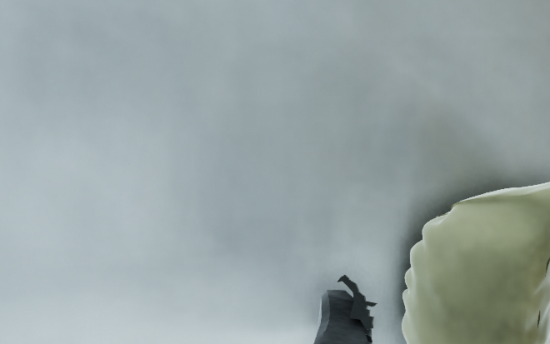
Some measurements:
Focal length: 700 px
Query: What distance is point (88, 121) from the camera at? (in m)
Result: Around 0.123 m.
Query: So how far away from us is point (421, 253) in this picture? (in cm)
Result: 11.5 cm, roughly.
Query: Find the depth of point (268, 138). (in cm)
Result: It's roughly 12.4 cm from the lens.
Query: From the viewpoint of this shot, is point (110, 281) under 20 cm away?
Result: Yes
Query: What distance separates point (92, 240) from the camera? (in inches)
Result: Somewhere near 5.0 in.
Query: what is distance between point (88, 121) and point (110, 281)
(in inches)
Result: Somewhere around 1.2 in.
